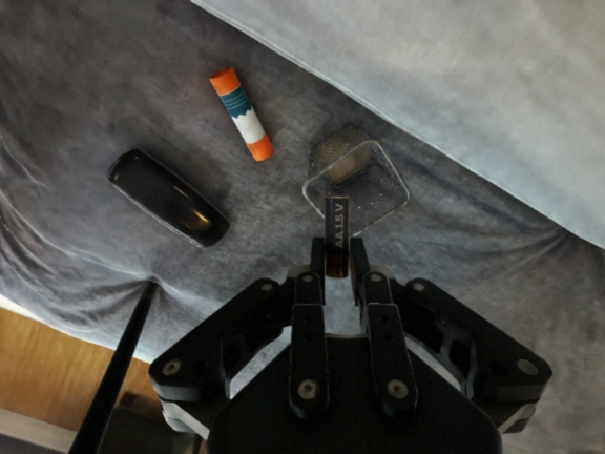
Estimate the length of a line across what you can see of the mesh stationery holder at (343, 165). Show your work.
Actual span: about 9.9 cm
Edges: (313, 206), (389, 155)
Span in the image = sqrt((389 - 313)^2 + (206 - 155)^2) = 92 px
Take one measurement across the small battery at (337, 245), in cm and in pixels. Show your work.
Actual span: about 4.8 cm
Edges: (337, 196), (337, 279)
Span in the image = 279 - 196 = 83 px
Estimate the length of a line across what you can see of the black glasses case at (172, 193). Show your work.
Actual span: about 6.1 cm
Edges: (155, 217), (183, 179)
Span in the image = sqrt((183 - 155)^2 + (217 - 179)^2) = 47 px
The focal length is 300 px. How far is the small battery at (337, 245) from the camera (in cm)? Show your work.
Depth = focal length * actual span / span in the image = 300 * 4.8 / 83 = 17.3 cm
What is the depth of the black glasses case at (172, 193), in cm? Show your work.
Depth = focal length * actual span / span in the image = 300 * 6.1 / 47 = 38.9 cm
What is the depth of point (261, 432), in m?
0.08
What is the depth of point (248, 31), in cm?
23.5
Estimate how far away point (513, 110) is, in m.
0.21
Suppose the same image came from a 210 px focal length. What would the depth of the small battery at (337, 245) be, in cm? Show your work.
Depth = focal length * actual span / span in the image = 210 * 4.8 / 83 = 12.1 cm
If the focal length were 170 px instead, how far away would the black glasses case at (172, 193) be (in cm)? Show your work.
Depth = focal length * actual span / span in the image = 170 * 6.1 / 47 = 22.1 cm
